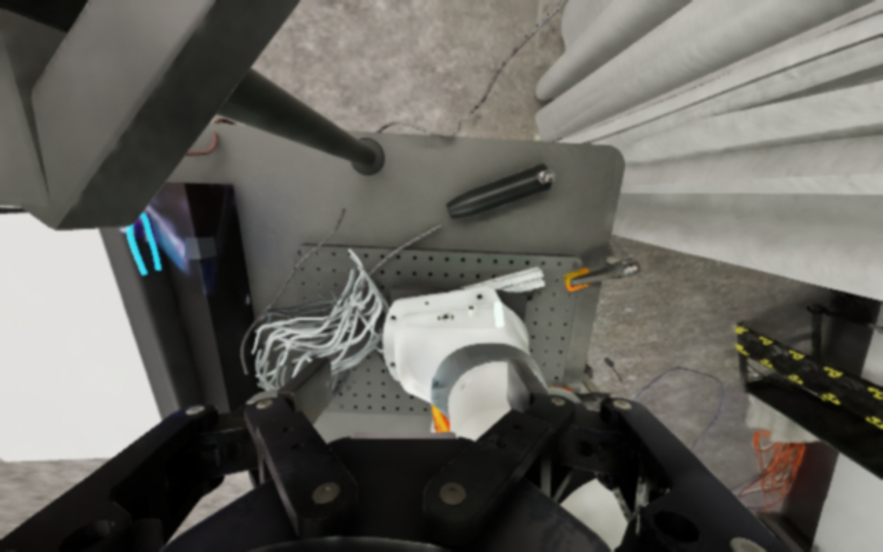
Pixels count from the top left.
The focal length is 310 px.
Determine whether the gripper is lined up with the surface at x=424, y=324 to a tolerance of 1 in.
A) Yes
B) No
B)
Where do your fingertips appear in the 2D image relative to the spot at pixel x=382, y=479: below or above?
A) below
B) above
B)
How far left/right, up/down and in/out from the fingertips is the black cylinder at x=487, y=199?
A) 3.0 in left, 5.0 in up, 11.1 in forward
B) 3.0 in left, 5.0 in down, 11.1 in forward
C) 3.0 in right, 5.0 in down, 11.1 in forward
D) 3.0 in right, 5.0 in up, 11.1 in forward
D)
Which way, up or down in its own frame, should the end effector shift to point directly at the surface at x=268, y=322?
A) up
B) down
B)
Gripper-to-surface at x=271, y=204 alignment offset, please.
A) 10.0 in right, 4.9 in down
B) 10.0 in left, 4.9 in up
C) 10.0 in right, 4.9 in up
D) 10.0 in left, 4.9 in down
B)
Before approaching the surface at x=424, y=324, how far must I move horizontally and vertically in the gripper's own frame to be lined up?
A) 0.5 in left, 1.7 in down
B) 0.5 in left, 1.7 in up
A)
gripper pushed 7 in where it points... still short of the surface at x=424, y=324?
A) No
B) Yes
B)
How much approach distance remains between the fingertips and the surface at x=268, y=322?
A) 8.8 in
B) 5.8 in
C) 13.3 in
C)
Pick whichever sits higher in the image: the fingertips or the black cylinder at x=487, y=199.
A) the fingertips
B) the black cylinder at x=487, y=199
B)
